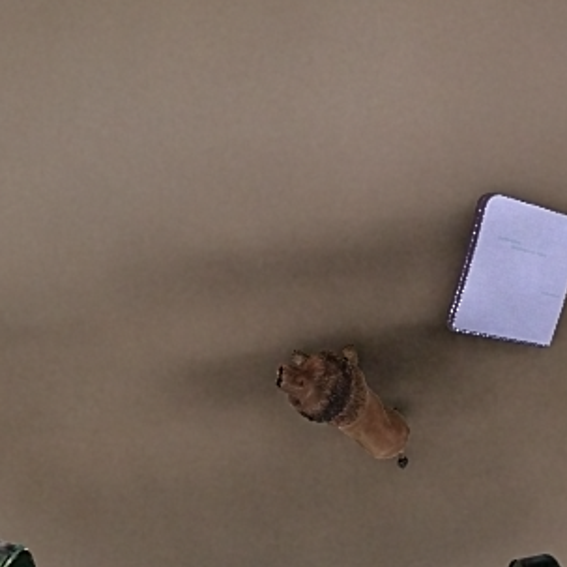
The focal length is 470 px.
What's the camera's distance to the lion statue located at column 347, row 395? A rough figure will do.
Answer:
9 in or so.
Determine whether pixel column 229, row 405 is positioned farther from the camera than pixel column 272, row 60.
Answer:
Yes.
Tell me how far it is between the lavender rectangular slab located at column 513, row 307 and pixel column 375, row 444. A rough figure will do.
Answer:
Around 5 in.
